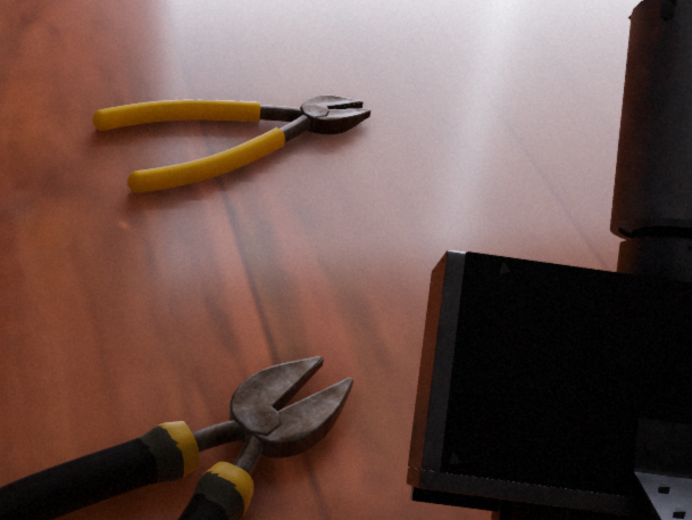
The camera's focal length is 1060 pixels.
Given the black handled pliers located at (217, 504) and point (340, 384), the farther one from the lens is point (340, 384).
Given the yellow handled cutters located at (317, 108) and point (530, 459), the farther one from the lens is the yellow handled cutters located at (317, 108).
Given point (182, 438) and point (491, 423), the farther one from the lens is point (182, 438).
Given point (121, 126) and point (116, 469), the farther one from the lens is point (121, 126).
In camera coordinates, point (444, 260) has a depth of 34.6 cm.
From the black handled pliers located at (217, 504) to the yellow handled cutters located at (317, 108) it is 30.8 cm.
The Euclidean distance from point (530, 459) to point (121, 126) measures 38.1 cm.
